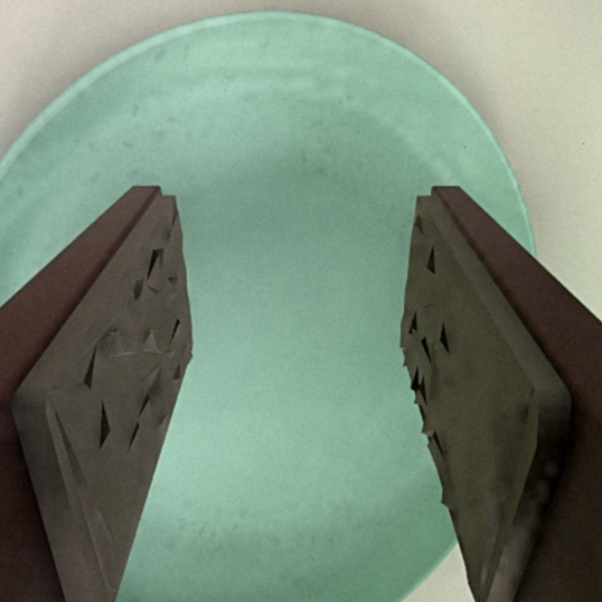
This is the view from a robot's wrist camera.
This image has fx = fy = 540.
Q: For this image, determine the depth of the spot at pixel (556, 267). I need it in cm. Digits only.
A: 25
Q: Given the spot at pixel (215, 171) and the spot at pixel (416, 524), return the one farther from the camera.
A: spot at pixel (416, 524)
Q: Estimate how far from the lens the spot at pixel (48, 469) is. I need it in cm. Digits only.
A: 3
